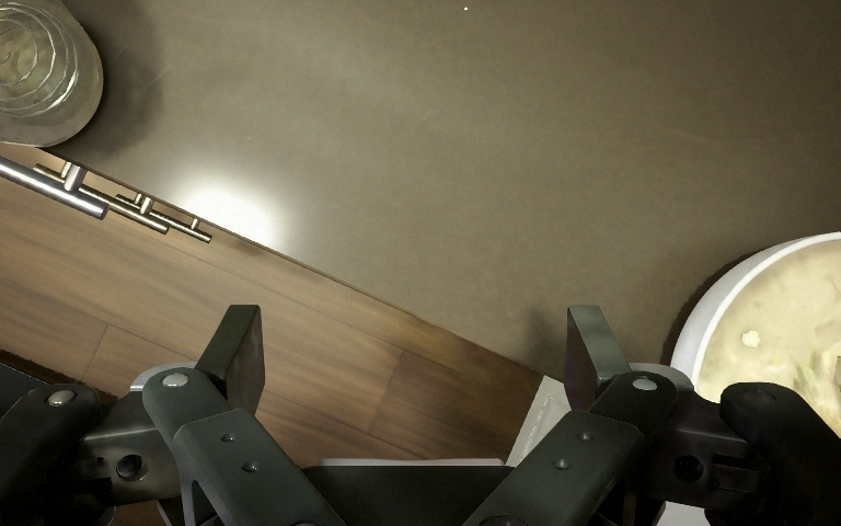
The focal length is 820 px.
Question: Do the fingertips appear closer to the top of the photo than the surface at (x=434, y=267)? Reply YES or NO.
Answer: NO.

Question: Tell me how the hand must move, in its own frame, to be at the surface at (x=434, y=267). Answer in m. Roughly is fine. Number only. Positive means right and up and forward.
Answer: (0.01, -0.06, 0.21)

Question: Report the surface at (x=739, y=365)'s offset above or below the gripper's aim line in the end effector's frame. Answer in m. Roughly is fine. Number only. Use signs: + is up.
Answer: -0.09

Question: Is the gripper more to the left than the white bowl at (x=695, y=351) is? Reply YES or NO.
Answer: YES.

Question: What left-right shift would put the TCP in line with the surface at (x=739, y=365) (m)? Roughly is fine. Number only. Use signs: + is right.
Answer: 0.15

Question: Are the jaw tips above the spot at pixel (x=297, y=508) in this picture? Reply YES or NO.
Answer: YES.

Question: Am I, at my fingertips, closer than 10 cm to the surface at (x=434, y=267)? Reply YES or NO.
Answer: NO.

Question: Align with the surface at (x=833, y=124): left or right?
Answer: right

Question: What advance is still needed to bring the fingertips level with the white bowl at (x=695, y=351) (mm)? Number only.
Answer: 152

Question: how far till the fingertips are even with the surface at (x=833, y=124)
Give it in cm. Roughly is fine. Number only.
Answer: 27

